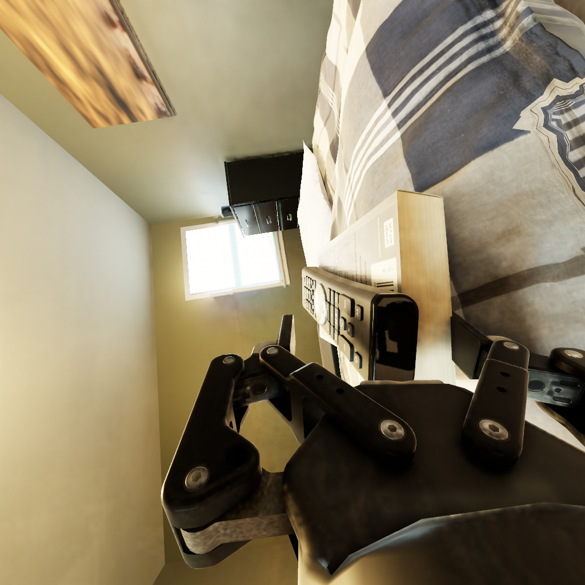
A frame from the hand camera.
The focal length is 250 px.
Operator: In this wrist-cam shot, is the spot at pixel (x=381, y=29) right of the fingers? Return a boolean.
Robot: True
Operator: As viewed from the wrist camera, by how much is the spot at pixel (x=408, y=14) above or below the gripper's line?
Robot: Up 20.3 centimeters.
Operator: Determine the axial distance between the fingertips and the spot at pixel (x=408, y=14).
Robot: Approximately 10.7 centimeters.
Operator: For alignment with the spot at pixel (x=408, y=14), what lateral step should the arm take?
Robot: Right 3.9 centimeters.
Operator: how much distance between gripper fingers and the spot at pixel (x=313, y=302)
Robot: Approximately 7.2 centimeters.
Operator: End effector frame, image vertical: up or down toward the spot at pixel (x=381, y=29)?
Robot: Up.
Operator: What forward distance along the gripper's axis separates the fingertips from the spot at pixel (x=381, y=29)?
Robot: Approximately 12.1 centimeters.
